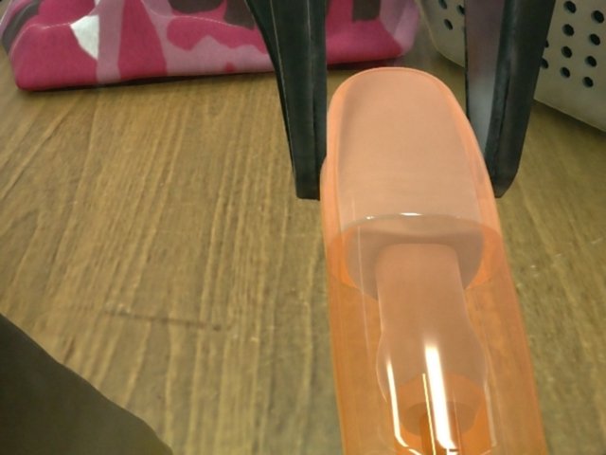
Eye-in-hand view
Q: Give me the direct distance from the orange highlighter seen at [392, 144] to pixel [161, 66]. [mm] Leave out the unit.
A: 315
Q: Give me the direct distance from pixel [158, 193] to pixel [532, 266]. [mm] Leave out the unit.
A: 164
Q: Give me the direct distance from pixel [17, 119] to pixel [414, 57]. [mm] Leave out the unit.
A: 231
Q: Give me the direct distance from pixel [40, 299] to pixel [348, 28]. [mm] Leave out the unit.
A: 239
